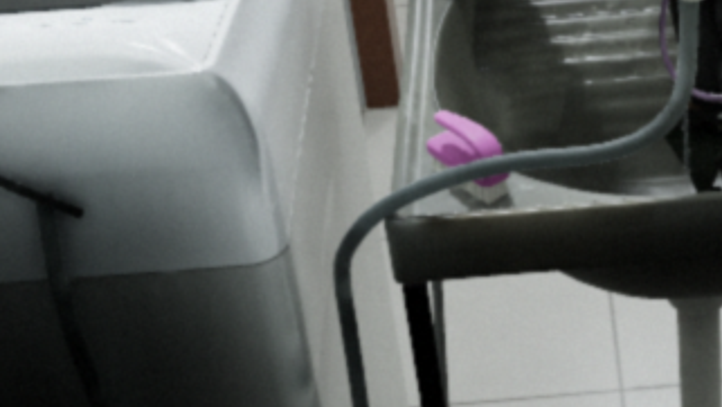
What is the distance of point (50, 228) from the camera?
127.7 cm

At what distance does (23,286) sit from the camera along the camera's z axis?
132.9 centimetres

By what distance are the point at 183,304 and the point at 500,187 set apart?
0.924 ft

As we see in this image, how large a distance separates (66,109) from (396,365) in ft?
3.172

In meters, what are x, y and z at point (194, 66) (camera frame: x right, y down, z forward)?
(-0.127, -0.106, 1.225)

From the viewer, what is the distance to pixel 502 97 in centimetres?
158.3

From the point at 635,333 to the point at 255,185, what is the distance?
1321mm

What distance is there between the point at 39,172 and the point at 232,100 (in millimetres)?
165

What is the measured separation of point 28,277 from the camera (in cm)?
132.4

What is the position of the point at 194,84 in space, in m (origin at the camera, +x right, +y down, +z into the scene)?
(-0.126, -0.091, 1.217)

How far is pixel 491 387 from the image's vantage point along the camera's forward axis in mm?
2410

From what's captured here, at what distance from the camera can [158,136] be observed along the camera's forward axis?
4.073 feet

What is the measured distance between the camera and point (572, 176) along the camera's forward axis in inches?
61.95

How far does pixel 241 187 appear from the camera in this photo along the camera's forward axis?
1262mm

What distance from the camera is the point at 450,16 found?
5.114 feet

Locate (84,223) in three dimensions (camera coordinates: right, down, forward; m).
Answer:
(-0.219, 0.015, 1.290)
